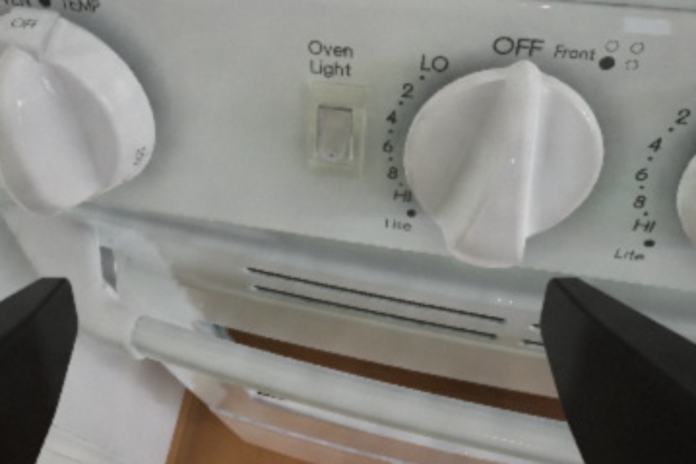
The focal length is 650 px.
the small light switch distance along gripper axis = 0.092 m
sideways alignment to the stove knob at [462, 150] = 0.040 m right
lateral correction for the small light switch = right
side shift to align with the oven knob at [94, 142] = 0.062 m left
fingers to the stove knob at [462, 150] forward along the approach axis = 0.071 m
the oven knob at [94, 142] forward separation from the gripper tips along the tool axis = 0.091 m
